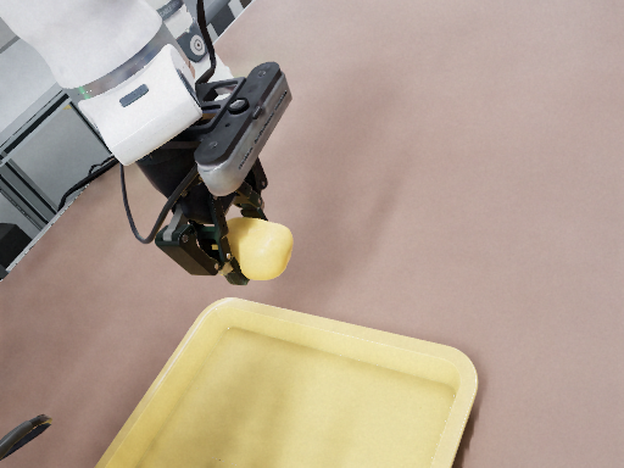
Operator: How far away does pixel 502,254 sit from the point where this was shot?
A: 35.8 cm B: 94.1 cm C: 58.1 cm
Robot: C
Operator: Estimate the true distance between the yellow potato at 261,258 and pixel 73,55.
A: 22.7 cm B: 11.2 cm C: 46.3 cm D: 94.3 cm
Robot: A
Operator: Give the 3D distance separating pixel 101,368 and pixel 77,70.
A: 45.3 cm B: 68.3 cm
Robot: A
